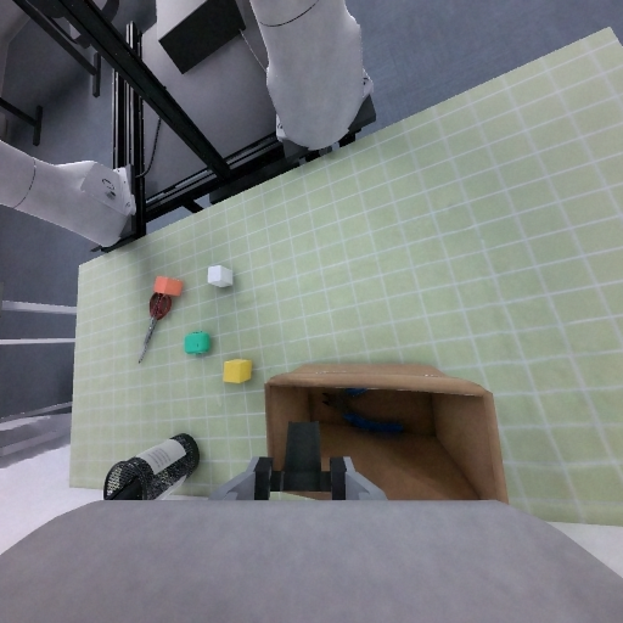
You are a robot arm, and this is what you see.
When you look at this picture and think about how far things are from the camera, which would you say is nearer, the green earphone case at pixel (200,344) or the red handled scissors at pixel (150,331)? The green earphone case
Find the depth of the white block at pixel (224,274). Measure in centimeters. 36.5 centimeters
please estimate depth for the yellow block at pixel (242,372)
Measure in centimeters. 32.3 centimeters
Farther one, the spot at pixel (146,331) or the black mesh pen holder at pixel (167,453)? The spot at pixel (146,331)
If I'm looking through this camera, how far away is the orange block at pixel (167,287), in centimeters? 39.5 centimeters
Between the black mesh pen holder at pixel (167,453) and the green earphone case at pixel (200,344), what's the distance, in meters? 0.188 meters
